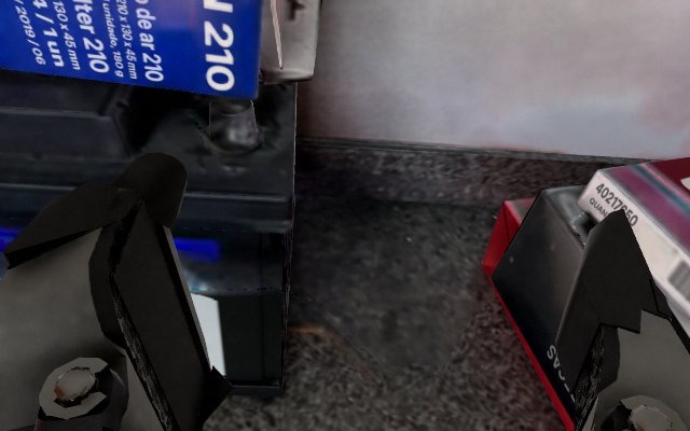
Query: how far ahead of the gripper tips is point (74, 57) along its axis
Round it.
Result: Point (74, 57): 9 cm.
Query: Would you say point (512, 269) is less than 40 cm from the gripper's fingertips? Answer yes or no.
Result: yes
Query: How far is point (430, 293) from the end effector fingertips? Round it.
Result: Around 27 cm to point (430, 293).
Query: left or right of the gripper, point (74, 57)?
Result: That's left.
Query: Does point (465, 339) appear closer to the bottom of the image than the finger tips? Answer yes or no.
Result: Yes.
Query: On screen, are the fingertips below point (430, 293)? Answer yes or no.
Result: No.
